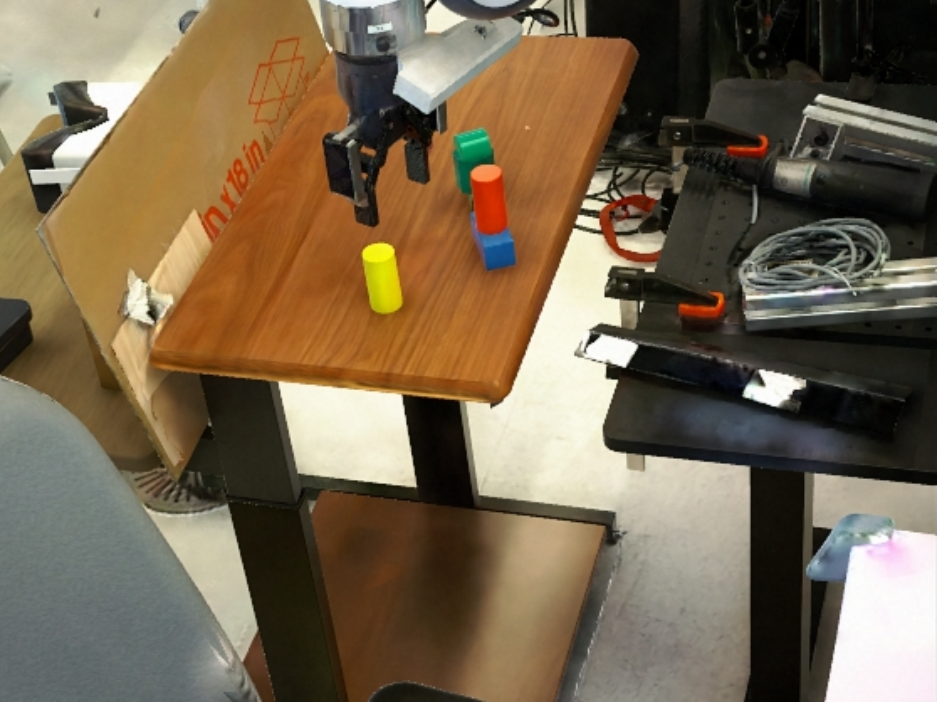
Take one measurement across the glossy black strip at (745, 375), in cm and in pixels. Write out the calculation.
Physical size ≈ 28.7 cm
Edges: (582, 337), (899, 411)
Size in pixels = √((899 - 582)² + (411 - 337)²) = 326 px
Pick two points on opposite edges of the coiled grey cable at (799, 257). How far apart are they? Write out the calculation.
Physical size ≈ 12.9 cm
Edges: (742, 265), (889, 247)
Size in pixels = √((889 - 742)² + (265 - 247)²) = 148 px
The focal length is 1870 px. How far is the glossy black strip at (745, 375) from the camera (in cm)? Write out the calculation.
Distance from the camera = focal length × physical size / size in pixels = 1870 × 28.7 / 326 = 164.6 cm
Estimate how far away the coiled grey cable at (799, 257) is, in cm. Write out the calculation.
Distance from the camera = focal length × physical size / size in pixels = 1870 × 12.9 / 148 = 163.0 cm
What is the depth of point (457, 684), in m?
2.289
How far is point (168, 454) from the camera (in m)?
1.800
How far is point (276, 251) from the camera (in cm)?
184.7
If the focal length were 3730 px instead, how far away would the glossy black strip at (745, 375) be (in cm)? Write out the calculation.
Distance from the camera = focal length × physical size / size in pixels = 3730 × 28.7 / 326 = 328.4 cm
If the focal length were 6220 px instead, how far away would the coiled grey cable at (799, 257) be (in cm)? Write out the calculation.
Distance from the camera = focal length × physical size / size in pixels = 6220 × 12.9 / 148 = 542.1 cm
